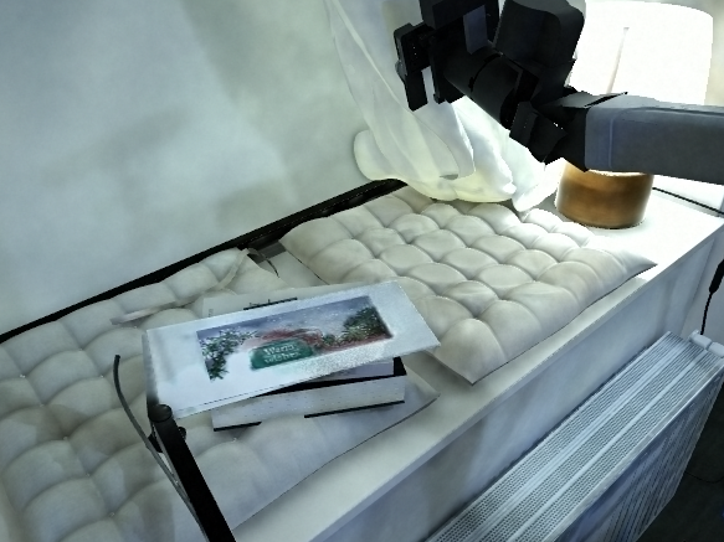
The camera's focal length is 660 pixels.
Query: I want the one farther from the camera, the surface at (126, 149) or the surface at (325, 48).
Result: the surface at (325, 48)
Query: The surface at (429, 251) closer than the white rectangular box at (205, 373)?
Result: nope
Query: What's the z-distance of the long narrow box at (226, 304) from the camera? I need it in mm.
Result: 781 mm
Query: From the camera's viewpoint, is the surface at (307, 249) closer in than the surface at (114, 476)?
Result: nope
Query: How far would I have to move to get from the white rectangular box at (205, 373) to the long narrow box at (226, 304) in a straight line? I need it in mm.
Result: 117 mm
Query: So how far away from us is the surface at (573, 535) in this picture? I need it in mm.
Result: 969 mm
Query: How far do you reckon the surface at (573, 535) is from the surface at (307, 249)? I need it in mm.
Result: 579 mm
